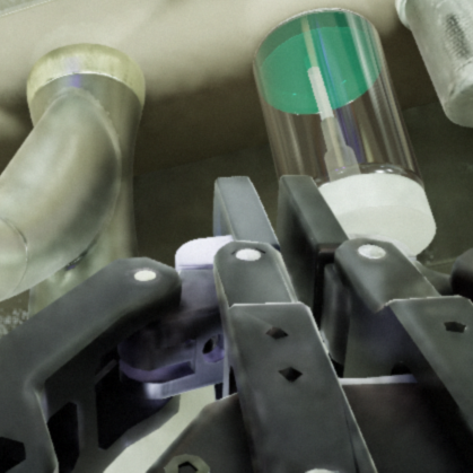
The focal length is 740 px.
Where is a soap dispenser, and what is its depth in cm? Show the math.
Pixel: (323, 110)
Edge pixels: (265, 123), (396, 93)
Size in the image = √((396 - 265)² + (123 - 93)²) = 134 px
Real size ≈ 6.0 cm
Distance from the camera = focal length · real size / size in the image = 740 · 6.0 / 134 = 33.1 cm
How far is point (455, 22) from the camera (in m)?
0.312
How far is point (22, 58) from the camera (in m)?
0.368
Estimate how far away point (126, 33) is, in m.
0.359
